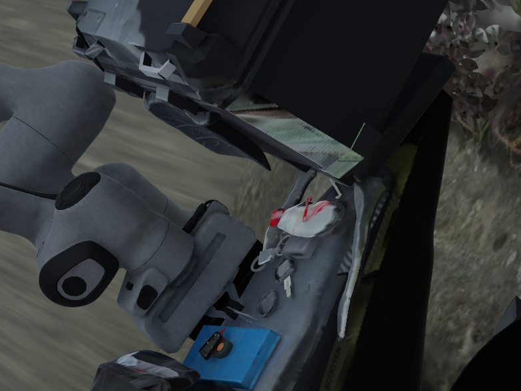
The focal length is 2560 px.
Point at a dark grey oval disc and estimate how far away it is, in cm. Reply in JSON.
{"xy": [267, 302], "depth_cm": 343.1}
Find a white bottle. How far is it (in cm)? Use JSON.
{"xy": [320, 222], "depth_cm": 338.1}
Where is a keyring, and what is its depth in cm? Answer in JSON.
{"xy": [264, 255], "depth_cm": 349.6}
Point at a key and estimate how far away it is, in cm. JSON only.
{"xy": [281, 269], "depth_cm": 343.5}
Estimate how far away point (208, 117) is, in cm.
322.5
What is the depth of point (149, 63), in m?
3.196
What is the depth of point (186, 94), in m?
3.202
